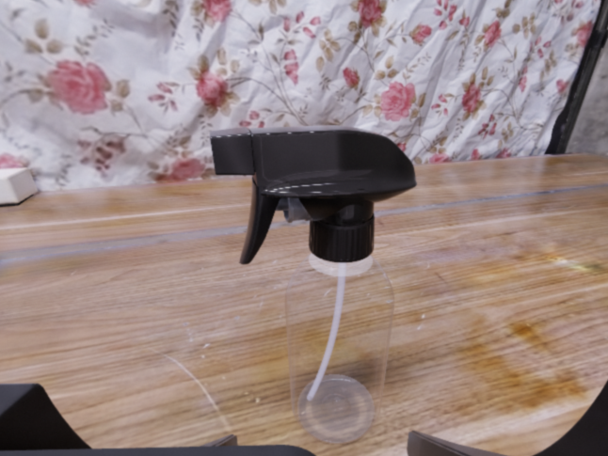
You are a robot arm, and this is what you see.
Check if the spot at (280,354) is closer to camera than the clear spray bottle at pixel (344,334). no
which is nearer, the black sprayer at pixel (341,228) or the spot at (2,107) the black sprayer at pixel (341,228)
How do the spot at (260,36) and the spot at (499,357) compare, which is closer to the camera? the spot at (499,357)
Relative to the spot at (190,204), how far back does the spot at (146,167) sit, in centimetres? 9.1 centimetres
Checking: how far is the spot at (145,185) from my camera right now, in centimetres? 68.6 centimetres
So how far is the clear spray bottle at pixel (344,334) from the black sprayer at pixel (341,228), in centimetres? 5.1 centimetres
